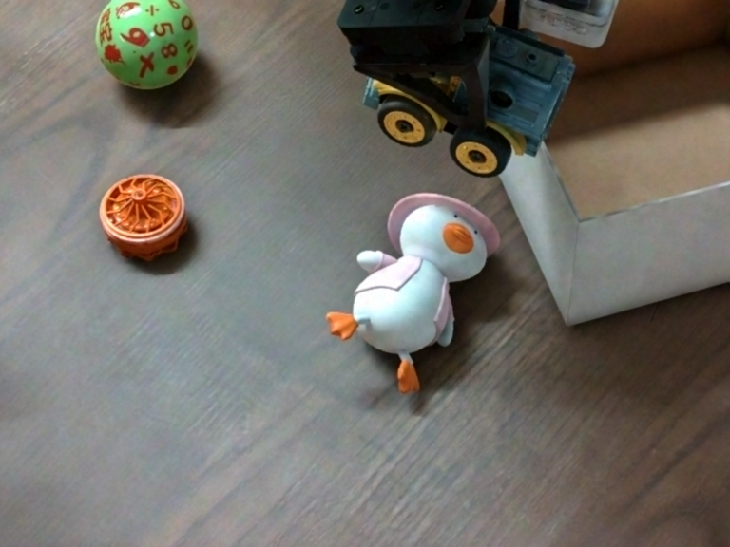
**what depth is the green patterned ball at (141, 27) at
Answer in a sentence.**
The camera is separated from the green patterned ball at (141, 27) by 43.0 in.

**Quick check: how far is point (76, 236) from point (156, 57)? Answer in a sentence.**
A straight line from point (76, 236) to point (156, 57) would be 4.9 in long.

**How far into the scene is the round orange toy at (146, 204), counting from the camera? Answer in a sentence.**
The estimated depth of the round orange toy at (146, 204) from the camera is 41.3 in.

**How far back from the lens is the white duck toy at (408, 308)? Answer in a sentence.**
In this image, the depth of the white duck toy at (408, 308) is roughly 38.7 in.

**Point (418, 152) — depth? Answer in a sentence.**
Point (418, 152) has a depth from the camera of 43.5 in.

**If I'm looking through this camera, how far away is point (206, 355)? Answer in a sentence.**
From the lens, point (206, 355) is about 40.2 in away.

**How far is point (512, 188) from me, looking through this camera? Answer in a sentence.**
Point (512, 188) has a depth from the camera of 42.0 in.

